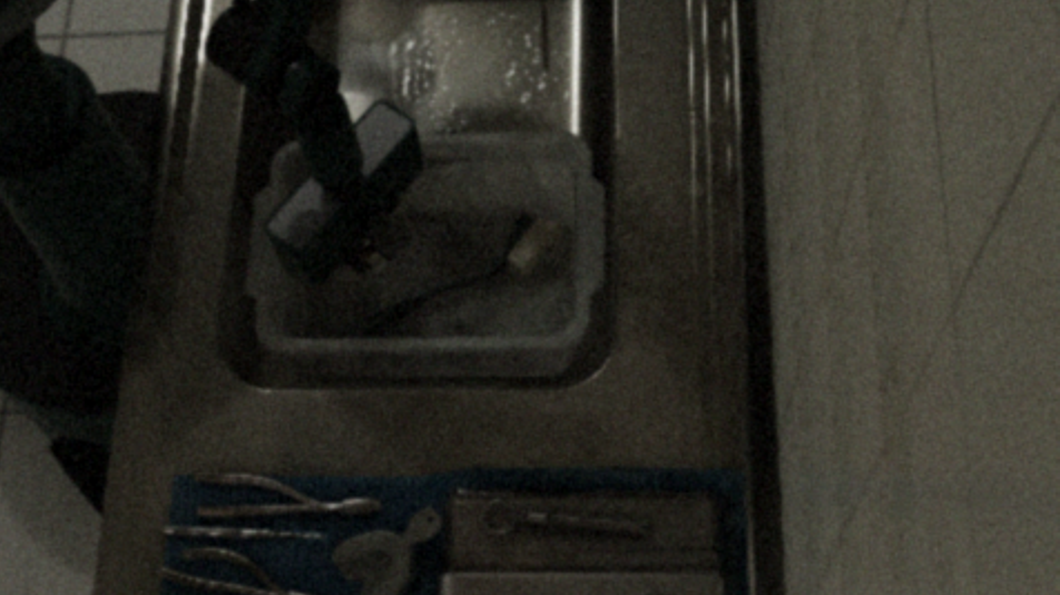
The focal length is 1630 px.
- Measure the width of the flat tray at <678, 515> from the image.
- Roughly 0.06 m.
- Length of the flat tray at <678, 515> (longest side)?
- Roughly 0.21 m.
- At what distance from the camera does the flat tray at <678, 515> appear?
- Roughly 1.25 m.
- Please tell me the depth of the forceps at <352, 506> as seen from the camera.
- Roughly 1.31 m.
